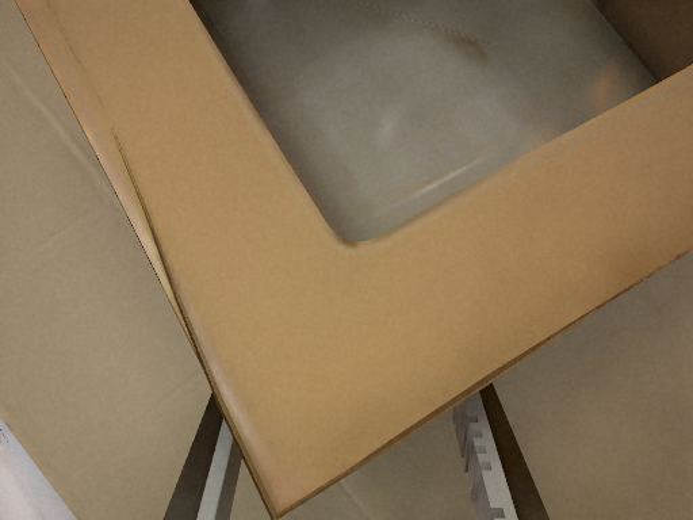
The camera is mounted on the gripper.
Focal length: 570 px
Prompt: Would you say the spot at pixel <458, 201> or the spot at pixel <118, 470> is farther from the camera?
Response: The spot at pixel <118, 470>.

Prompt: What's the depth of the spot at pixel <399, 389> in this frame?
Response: 93 mm.

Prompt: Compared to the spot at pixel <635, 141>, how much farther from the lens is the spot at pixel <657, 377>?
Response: 99 mm.

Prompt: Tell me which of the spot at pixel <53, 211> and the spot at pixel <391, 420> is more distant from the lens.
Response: The spot at pixel <53, 211>.

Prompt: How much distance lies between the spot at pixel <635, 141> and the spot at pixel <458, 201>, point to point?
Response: 34 mm.

